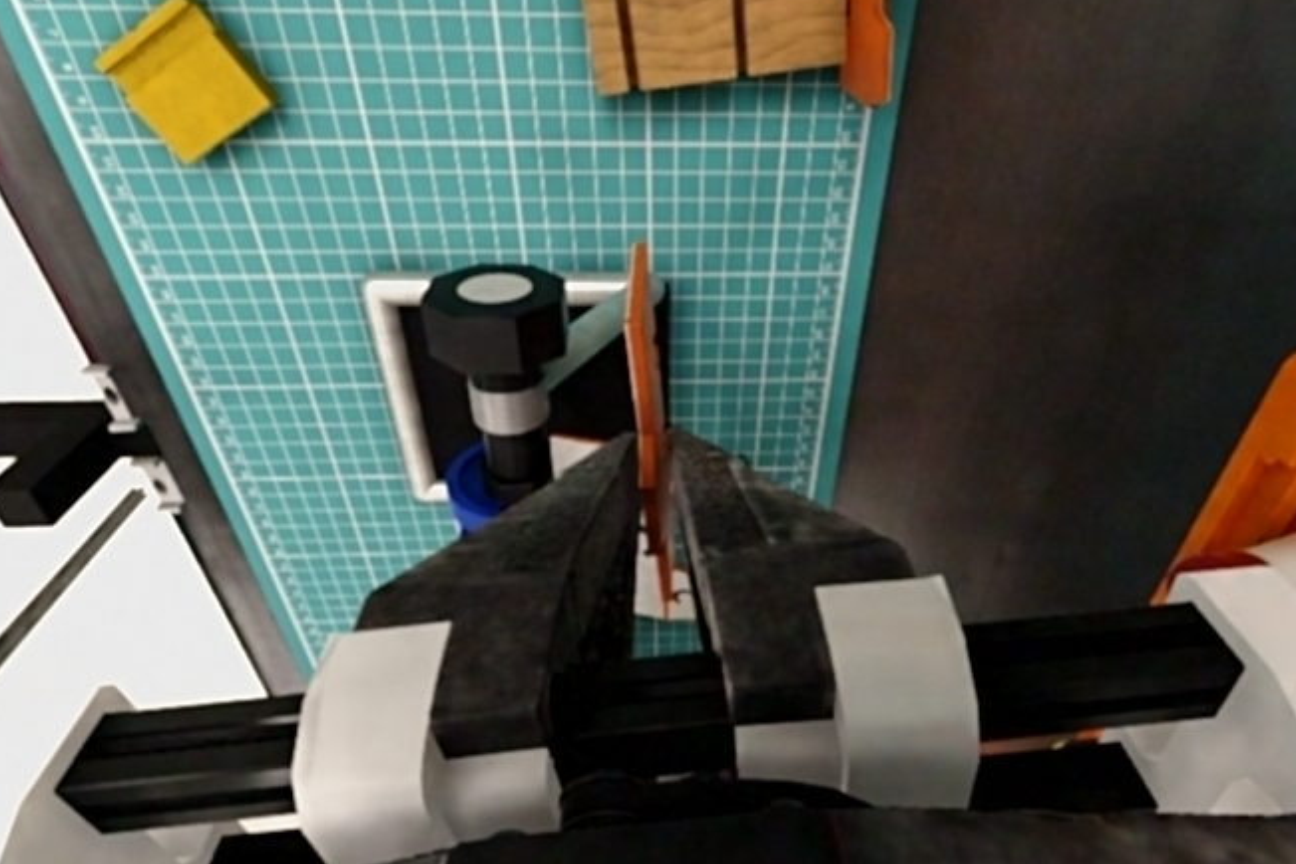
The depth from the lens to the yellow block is 9.3 inches.
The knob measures 1.5 inches across.
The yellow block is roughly 1.6 inches across.
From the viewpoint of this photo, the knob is 7.5 inches away.
